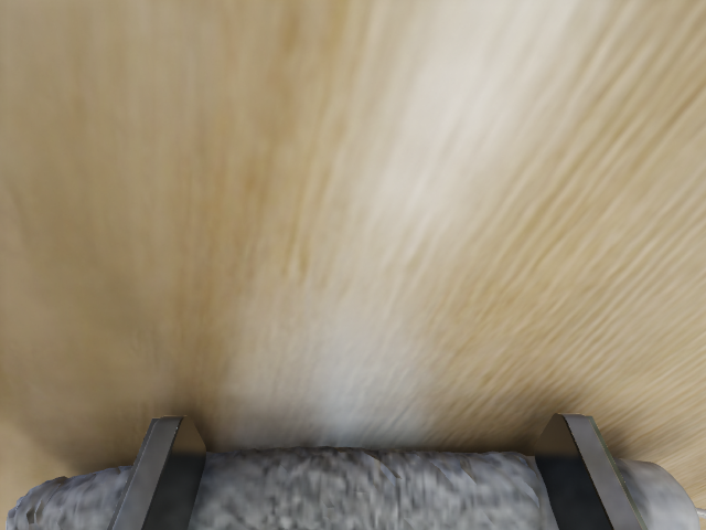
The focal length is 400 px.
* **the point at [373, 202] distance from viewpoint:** 2.6 inches
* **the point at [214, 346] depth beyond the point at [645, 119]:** 1.2 inches
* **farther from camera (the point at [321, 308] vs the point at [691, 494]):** The point at [691, 494]
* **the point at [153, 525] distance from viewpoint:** 3.1 inches
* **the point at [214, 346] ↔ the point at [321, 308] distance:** 1.0 inches
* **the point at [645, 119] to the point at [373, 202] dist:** 1.6 inches
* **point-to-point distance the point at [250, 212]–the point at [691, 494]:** 7.4 inches
